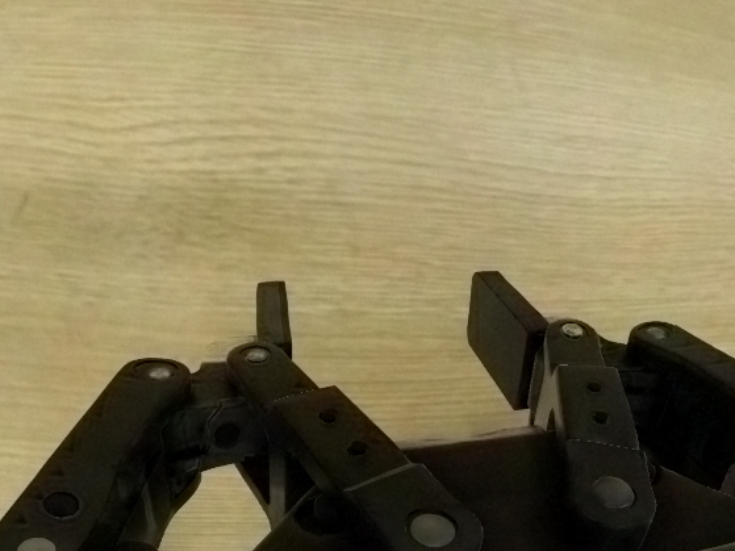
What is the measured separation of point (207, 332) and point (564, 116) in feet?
0.638

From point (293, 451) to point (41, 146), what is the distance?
0.663ft

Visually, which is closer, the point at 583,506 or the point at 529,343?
the point at 583,506

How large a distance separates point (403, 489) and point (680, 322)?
323mm

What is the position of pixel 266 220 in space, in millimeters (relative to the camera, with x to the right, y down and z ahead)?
(-43, -23, 266)

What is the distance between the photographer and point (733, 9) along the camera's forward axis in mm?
301

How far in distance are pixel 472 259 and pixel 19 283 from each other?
0.677 feet

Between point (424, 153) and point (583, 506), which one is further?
point (424, 153)

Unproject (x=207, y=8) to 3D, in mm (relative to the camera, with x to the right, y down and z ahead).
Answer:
(-64, -108, 234)

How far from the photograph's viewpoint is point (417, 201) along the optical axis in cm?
28.1

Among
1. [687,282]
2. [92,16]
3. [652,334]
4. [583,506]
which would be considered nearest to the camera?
[583,506]

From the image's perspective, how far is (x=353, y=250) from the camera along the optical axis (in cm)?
28.0

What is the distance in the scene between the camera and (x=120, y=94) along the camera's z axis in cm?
23.5

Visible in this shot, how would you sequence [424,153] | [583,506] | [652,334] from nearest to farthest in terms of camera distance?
1. [583,506]
2. [652,334]
3. [424,153]

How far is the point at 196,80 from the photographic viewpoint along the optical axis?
0.242 m

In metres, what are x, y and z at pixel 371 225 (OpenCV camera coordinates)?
(0.002, -0.022, 0.279)

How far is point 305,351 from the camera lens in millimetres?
289

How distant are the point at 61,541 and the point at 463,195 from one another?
24.2 cm

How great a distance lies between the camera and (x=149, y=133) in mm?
243

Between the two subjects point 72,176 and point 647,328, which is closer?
point 647,328

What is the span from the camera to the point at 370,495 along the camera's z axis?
7.7 centimetres

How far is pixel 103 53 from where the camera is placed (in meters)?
0.229

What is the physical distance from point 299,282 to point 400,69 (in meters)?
0.103
